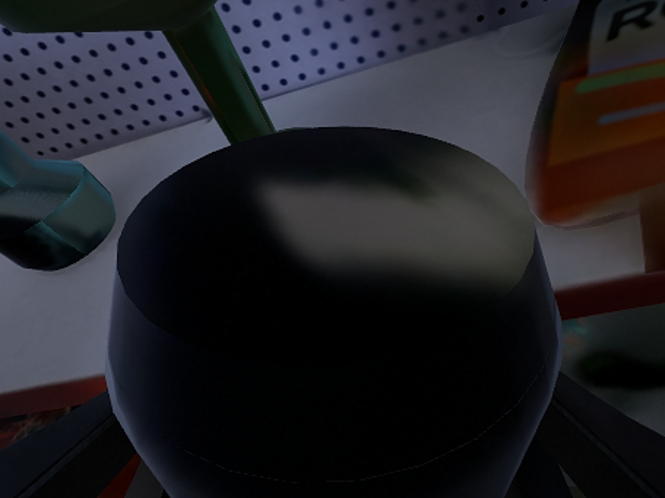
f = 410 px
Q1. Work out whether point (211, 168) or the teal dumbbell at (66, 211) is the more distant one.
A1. It's the teal dumbbell at (66, 211).

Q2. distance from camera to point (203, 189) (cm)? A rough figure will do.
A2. 6 centimetres from the camera.

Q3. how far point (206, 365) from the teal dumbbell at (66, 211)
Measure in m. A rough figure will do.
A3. Approximately 0.28 metres.

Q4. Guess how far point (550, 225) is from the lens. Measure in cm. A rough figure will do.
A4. 18 centimetres from the camera.

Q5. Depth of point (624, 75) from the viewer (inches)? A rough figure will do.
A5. The camera is 8 inches from point (624, 75).

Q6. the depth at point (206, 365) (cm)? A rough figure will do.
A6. Around 4 centimetres.

